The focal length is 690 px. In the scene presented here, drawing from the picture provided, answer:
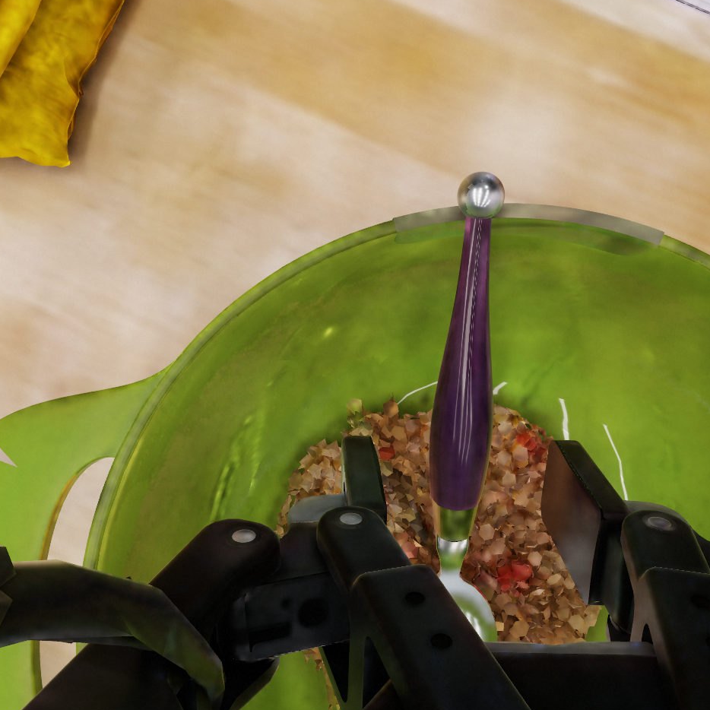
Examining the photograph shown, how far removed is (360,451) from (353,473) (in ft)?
0.036

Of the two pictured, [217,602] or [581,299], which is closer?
[217,602]

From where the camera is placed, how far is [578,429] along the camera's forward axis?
22.5cm

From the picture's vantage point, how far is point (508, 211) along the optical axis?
6.08 inches

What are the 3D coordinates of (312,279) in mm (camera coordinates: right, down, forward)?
(-10, -18, 166)

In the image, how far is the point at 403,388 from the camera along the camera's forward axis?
0.225 metres

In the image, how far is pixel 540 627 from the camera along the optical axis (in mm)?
219

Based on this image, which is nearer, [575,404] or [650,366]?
[650,366]

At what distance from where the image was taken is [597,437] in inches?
8.80

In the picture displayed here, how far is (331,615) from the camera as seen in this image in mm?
118

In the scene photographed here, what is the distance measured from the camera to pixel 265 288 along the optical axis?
152mm

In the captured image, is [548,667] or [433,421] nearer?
[548,667]

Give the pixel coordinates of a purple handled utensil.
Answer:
(458, 407)

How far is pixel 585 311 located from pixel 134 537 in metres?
0.137

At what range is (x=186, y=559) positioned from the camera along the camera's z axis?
0.107 metres

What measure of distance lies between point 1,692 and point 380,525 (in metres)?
0.095

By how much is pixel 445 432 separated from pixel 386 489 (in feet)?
0.189

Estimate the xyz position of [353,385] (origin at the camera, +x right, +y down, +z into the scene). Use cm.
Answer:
(-0.1, 1.0, 22.0)
